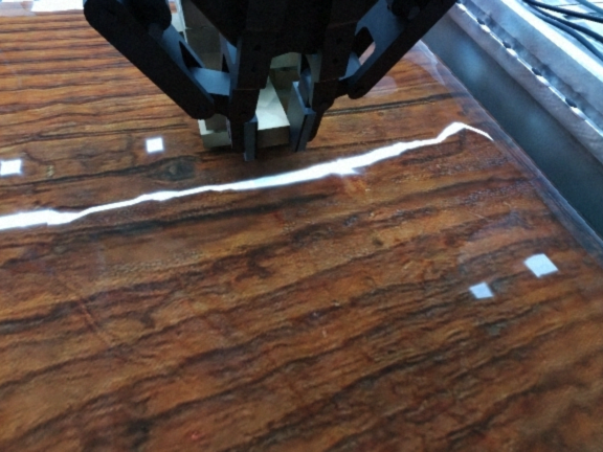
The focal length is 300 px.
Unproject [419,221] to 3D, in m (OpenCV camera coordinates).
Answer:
(0.089, -0.004, 0.234)

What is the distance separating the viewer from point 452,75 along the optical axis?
33.2 centimetres

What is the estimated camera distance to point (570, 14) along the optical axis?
25.0cm

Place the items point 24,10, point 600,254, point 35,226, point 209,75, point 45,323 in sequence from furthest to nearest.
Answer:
point 24,10, point 600,254, point 35,226, point 45,323, point 209,75

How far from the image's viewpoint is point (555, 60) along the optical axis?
25.0cm

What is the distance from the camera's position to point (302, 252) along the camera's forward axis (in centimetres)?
20.9

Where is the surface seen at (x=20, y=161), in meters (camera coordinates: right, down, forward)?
(-0.210, -0.048, 0.221)

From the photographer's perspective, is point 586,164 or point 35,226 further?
point 586,164

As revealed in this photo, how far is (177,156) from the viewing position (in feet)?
0.787

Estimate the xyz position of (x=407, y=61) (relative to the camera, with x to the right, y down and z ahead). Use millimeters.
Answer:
(116, -180, 336)

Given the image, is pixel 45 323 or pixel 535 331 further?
pixel 535 331

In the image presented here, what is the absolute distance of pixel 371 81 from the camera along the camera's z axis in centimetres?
14.7

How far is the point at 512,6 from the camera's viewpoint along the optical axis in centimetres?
27.3

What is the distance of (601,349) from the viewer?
0.196 m

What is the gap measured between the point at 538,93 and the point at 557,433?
256 millimetres

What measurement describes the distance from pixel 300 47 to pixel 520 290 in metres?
0.211

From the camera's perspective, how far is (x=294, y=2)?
101 millimetres

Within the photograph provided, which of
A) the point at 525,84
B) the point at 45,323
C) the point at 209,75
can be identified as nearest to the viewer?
the point at 209,75

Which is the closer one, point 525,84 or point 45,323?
point 45,323

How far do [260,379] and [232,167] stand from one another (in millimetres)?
154

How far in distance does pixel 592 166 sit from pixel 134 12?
332 mm

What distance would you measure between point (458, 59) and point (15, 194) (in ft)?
1.433

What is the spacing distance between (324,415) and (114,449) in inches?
4.09
